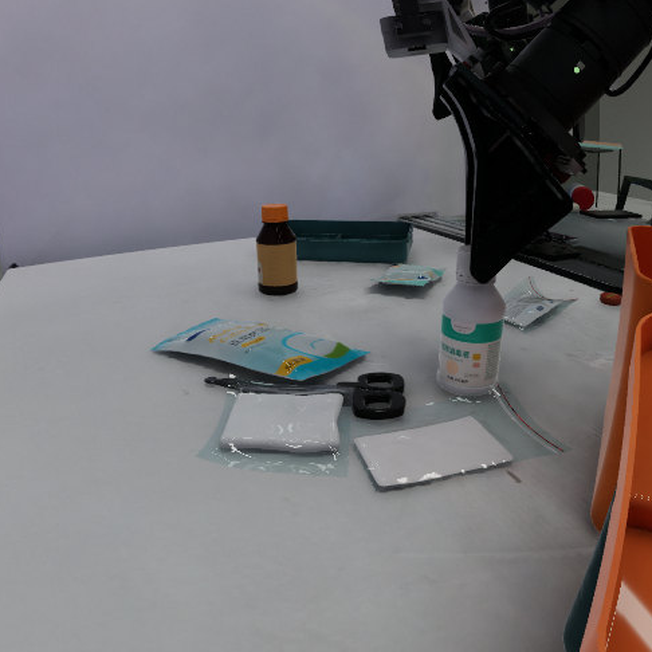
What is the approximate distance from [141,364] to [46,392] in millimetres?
84

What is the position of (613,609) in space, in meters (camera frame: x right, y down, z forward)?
(0.071, 0.067, 0.109)

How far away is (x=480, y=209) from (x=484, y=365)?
10.9 centimetres

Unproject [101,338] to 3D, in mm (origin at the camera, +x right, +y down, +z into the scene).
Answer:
(-210, 13, 490)

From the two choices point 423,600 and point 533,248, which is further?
point 533,248

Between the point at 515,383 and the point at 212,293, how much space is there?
361mm

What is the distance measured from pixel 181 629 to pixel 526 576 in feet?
0.49

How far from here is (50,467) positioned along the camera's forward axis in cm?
29.2

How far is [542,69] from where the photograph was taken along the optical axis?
293mm

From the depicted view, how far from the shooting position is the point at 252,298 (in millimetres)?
601

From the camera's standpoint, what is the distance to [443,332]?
1.248ft

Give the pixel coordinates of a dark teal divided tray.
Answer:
[365, 248]

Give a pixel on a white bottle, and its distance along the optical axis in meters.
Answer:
(474,310), 0.357 meters

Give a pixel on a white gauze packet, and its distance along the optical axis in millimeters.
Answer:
(275, 411), 340 millimeters

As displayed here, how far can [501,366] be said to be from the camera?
1.397 feet

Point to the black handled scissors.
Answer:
[376,396]

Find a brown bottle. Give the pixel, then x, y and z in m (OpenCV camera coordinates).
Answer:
(271,255), at (-0.058, -0.075, 0.587)

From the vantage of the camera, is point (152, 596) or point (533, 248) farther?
point (533, 248)

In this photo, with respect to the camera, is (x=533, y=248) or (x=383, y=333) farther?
(x=533, y=248)

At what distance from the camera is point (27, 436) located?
322 millimetres

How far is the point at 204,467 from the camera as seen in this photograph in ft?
0.99

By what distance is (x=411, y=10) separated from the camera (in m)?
0.30
